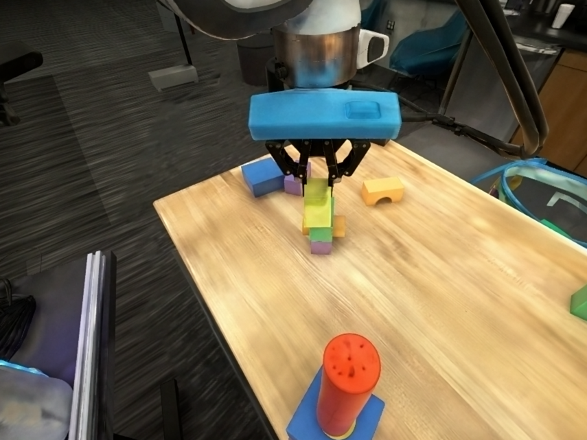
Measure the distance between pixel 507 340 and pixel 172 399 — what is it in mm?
1235

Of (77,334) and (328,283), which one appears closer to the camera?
(328,283)

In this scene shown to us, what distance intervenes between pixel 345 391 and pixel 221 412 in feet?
4.234

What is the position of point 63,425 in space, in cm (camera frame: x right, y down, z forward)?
(-33.7, 30.3, 43.6)

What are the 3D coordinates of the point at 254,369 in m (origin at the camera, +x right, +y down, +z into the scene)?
(-0.053, 0.205, 0.395)

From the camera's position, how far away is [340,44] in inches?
10.27

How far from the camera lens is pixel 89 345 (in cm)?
51.2

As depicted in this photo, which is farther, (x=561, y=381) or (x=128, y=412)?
(x=128, y=412)

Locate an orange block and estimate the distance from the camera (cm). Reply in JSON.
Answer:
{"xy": [378, 189], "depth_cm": 57.4}

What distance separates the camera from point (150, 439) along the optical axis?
3.800 feet

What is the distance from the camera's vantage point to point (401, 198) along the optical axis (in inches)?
24.05

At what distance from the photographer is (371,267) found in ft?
1.626

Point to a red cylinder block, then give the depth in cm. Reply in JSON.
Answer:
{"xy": [344, 397], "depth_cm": 17.9}

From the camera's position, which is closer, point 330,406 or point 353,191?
point 330,406

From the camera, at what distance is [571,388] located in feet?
1.160

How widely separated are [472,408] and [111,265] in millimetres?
720

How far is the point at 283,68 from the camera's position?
0.283 m

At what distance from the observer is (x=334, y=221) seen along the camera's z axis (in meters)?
0.498

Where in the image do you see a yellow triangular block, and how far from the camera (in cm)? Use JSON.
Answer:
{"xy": [321, 211], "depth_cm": 41.9}

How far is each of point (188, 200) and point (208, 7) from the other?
0.487 m
